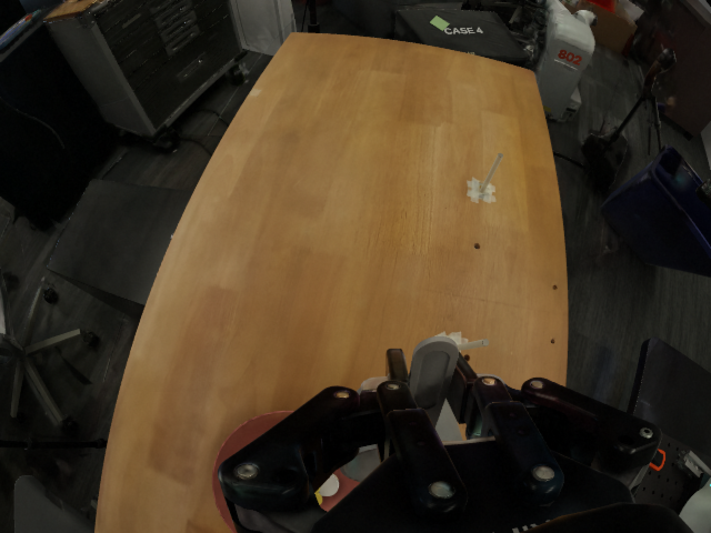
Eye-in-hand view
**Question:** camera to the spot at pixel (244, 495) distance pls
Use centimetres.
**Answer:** 6.7cm

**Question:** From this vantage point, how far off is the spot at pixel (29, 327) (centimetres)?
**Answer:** 100.8cm

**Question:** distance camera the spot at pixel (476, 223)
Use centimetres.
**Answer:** 48.3cm

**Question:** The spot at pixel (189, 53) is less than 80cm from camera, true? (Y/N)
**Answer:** N

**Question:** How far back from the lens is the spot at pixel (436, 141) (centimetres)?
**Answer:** 54.7cm

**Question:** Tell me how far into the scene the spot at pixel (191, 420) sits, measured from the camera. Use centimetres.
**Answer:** 37.4cm

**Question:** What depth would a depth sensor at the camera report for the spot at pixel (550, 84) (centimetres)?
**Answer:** 145.7cm

